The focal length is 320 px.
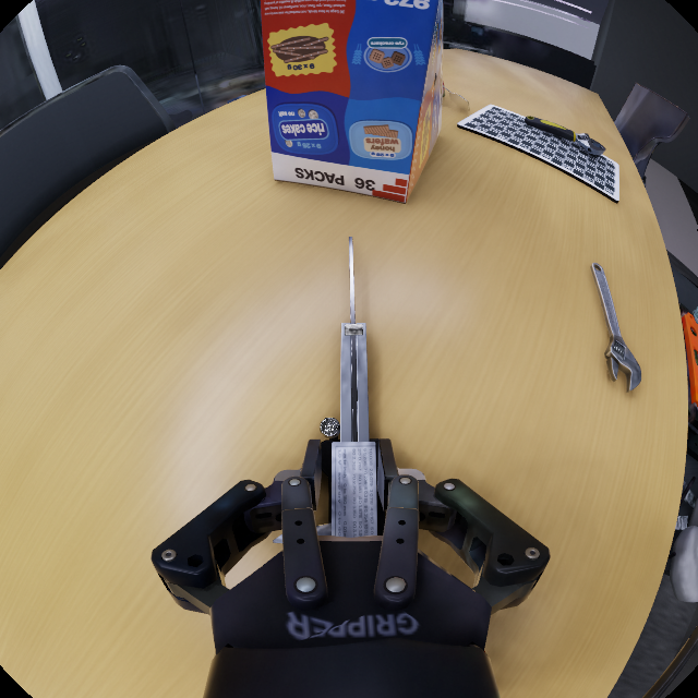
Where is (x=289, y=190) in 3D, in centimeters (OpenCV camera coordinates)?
(-6.7, -17.8, 33.0)

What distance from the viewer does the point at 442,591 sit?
0.248 feet

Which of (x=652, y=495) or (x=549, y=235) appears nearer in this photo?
(x=652, y=495)

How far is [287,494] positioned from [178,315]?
0.189 meters

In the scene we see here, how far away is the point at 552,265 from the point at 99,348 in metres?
0.429

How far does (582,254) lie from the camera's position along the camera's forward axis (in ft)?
0.921

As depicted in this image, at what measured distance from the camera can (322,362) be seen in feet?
0.716

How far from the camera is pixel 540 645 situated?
114 mm

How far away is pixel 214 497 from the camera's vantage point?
6.73 inches

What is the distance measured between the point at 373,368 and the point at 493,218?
223 mm

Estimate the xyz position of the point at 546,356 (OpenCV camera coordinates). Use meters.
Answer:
(0.152, 0.005, 0.218)

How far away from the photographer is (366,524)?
6.00 inches

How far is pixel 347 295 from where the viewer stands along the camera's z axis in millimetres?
248

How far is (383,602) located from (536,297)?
0.857ft

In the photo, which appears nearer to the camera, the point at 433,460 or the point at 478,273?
the point at 433,460

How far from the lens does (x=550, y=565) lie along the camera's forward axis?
5.58 inches

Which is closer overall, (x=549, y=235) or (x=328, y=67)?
(x=328, y=67)

